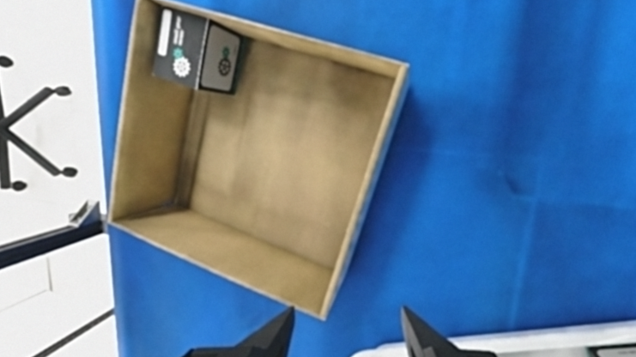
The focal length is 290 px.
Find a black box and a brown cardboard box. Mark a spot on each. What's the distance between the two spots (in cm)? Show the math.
Black box: pixel (196, 45), depth ~ 23.9 cm
Brown cardboard box: pixel (287, 212), depth ~ 30.3 cm
Difference in the image plane ~ 16.1 cm
Depth difference = 30.3 - 23.9 = 6.4 cm
Straight-line distance = sqrt(difference in the image plane**2 + depth difference**2) = sqrt(16.1**2 + 6.4**2) = 17.3 cm
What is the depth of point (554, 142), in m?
0.239
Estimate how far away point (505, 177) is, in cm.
25.1
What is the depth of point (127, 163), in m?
0.268
